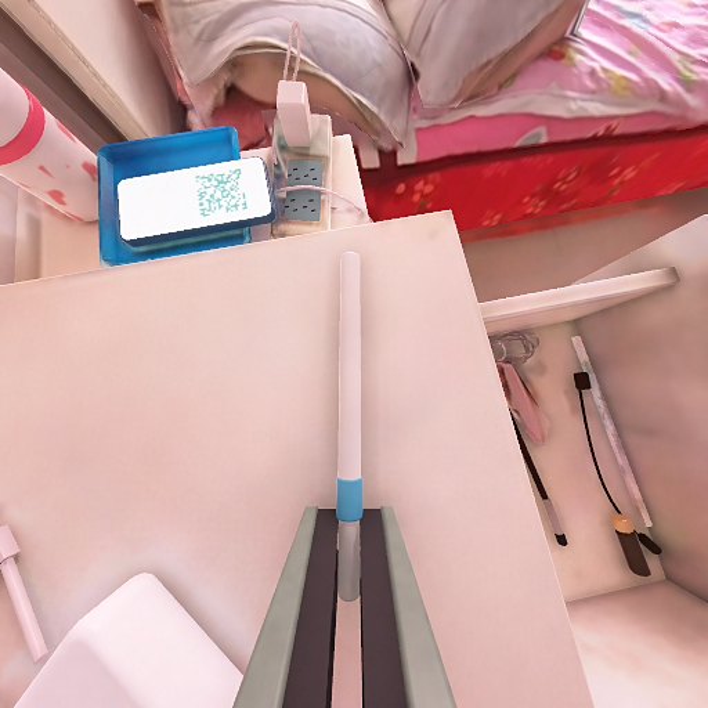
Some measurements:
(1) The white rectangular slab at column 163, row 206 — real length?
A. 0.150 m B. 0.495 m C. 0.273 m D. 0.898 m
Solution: A
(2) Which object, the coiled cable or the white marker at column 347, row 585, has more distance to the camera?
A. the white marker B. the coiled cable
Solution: B
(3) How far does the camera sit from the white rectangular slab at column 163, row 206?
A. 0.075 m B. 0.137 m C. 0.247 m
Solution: C
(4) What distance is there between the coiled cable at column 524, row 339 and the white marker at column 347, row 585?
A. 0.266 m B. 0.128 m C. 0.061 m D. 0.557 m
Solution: A
